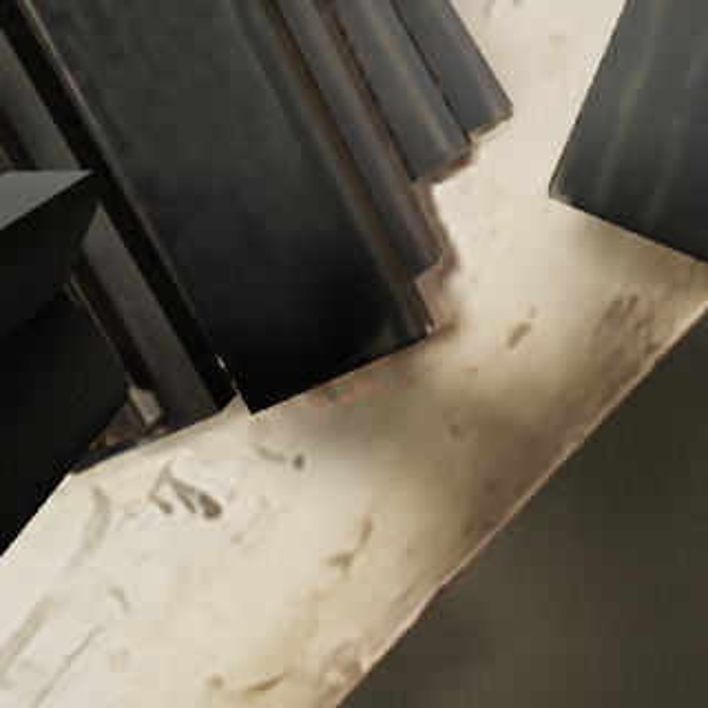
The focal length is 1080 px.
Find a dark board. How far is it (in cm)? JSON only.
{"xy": [259, 235], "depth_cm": 25.1}
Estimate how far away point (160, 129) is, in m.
0.245
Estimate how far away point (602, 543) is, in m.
1.261
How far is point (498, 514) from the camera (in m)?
0.350
